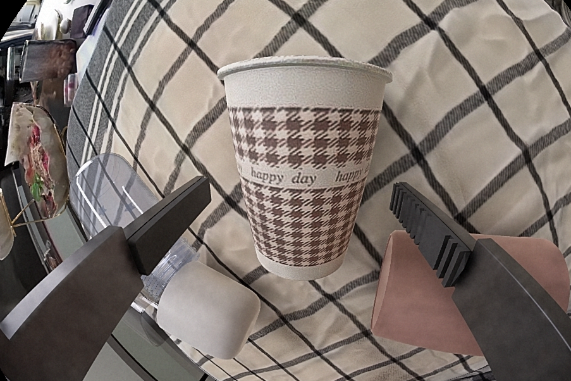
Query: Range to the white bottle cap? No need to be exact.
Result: About 6in
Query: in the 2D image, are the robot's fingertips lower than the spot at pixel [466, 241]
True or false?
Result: False
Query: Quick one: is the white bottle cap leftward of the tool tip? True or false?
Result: True
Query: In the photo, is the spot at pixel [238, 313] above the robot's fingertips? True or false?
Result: False
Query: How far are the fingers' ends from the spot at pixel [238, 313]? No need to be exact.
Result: About 4in
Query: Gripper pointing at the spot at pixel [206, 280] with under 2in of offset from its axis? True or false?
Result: False
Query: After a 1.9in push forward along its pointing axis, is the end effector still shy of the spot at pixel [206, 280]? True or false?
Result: False
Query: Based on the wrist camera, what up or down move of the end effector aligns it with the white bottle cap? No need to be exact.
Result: Down 3in
